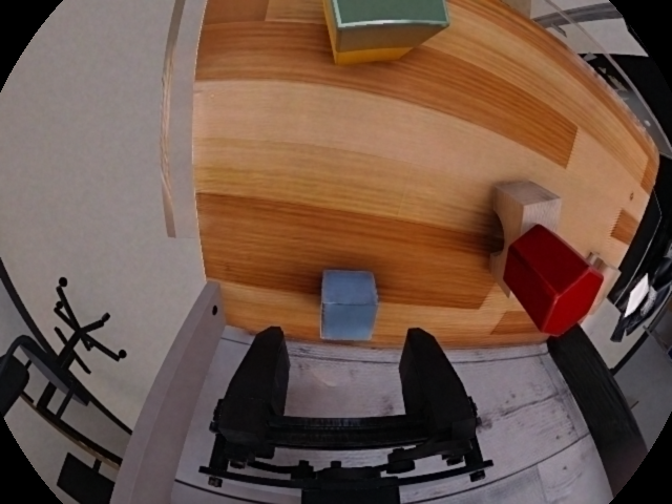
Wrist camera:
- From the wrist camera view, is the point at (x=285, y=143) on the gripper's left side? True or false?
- True.
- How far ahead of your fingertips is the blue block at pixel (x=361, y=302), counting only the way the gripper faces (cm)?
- About 2.2 centimetres.
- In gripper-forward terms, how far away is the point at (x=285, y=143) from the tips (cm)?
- About 5.0 centimetres.
